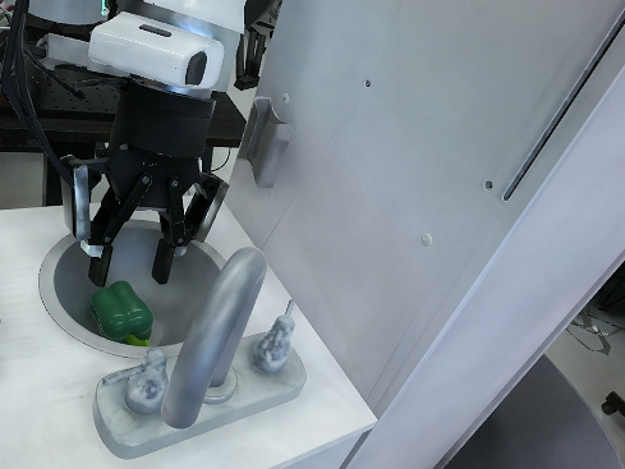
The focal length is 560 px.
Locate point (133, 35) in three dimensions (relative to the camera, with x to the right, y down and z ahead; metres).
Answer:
(-0.115, -0.128, 0.358)

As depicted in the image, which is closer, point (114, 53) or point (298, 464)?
point (114, 53)

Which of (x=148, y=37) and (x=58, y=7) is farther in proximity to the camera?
(x=58, y=7)

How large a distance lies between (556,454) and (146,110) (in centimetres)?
60.6

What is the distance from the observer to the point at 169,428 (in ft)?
1.194

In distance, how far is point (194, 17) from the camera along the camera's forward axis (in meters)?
0.388

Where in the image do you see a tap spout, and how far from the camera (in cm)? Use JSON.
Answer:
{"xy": [205, 353], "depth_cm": 26.3}

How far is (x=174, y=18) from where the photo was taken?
38.7cm

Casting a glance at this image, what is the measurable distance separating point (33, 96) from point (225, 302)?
0.737 m

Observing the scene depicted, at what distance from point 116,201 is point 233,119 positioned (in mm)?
645

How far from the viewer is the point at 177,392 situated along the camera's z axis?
271mm

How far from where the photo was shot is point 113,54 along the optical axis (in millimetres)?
353

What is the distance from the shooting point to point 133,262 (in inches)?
21.21

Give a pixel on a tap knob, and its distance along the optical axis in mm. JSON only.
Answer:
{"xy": [279, 336], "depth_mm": 405}

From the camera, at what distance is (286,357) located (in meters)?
0.417

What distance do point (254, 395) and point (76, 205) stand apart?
19.4 centimetres

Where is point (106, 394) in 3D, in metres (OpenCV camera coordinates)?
(-0.136, 0.105, 0.368)

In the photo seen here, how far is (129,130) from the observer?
41.8cm

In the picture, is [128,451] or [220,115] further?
[220,115]
